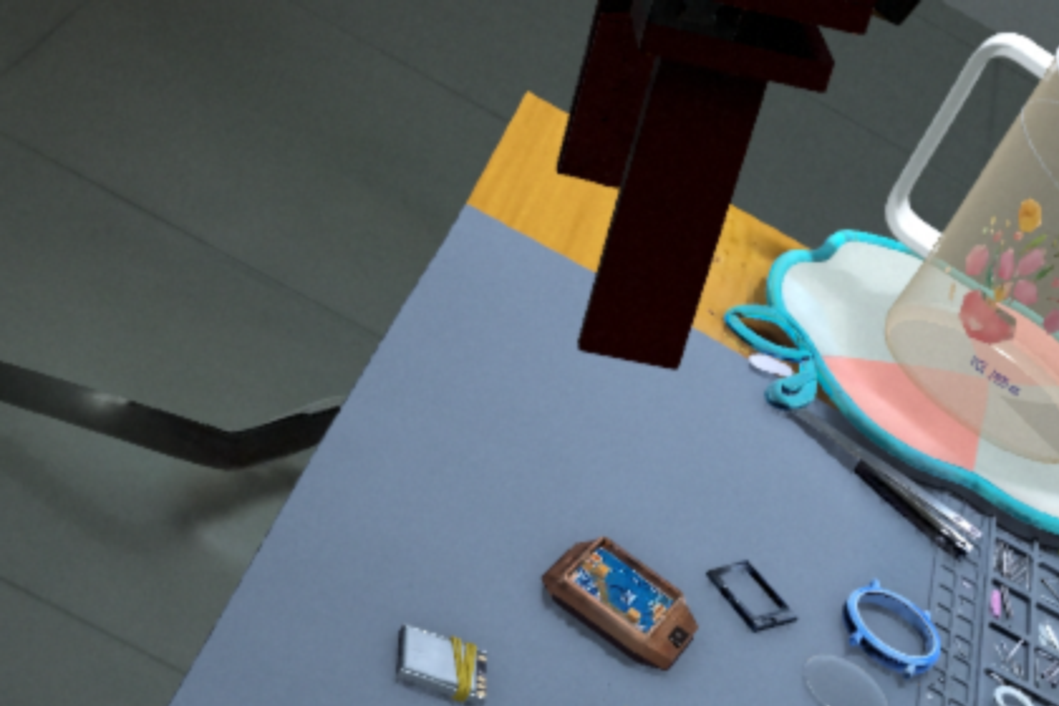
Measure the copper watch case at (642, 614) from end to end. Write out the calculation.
Real size ≈ 5.6 cm
Edge pixels: (562, 556), (687, 647)
Size in pixels = √((687 − 562)² + (647 − 556)²) = 155 px
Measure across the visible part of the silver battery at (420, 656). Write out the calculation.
Real size ≈ 2.0 cm
Edge pixels: (398, 649), (456, 668)
Size in pixels = √((456 − 398)² + (668 − 649)²) = 61 px
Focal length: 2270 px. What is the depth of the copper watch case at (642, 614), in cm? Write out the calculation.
Distance from the camera = focal length × real size ÷ size in pixels = 2270 × 5.6 ÷ 155 = 82.0 cm
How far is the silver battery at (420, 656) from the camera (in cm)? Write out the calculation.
Distance from the camera = focal length × real size ÷ size in pixels = 2270 × 2.0 ÷ 61 = 74.4 cm
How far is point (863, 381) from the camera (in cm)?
102.6
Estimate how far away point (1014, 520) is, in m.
1.016
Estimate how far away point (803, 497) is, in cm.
94.4
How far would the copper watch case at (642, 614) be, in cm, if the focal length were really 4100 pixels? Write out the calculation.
Distance from the camera = focal length × real size ÷ size in pixels = 4100 × 5.6 ÷ 155 = 148.1 cm
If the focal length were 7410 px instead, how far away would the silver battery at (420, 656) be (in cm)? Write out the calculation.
Distance from the camera = focal length × real size ÷ size in pixels = 7410 × 2.0 ÷ 61 = 243.0 cm
